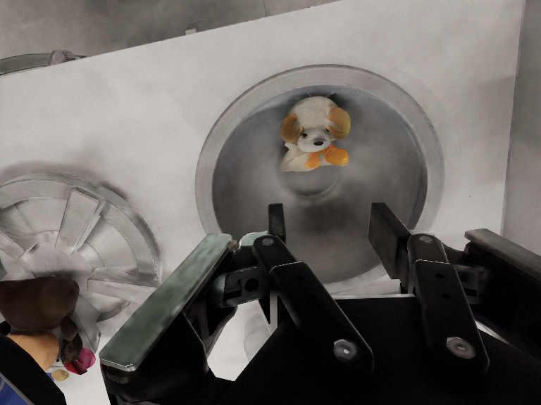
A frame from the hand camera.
Tell which is farther away: point (5, 261) or point (115, 384).
A) point (5, 261) B) point (115, 384)
-> A
Let me know the depth of point (98, 396).
A) 46.0 cm B) 30.6 cm
-> B
Guess how far point (432, 318) is from the lens.
A) 13.6 cm B) 8.2 cm C) 4.9 cm D) 22.6 cm
-> B
From point (115, 384), how far is point (415, 276)?
A) 4.0 cm B) 39.6 cm C) 18.4 cm D) 8.6 cm
-> D
From the camera's point of view, is point (58, 41) more than 31 cm away?
A) Yes B) No
-> A
If I'm looking through this camera, how far away is point (415, 276)?
A) 1.1 cm B) 4.9 cm C) 10.1 cm D) 2.3 cm
-> C
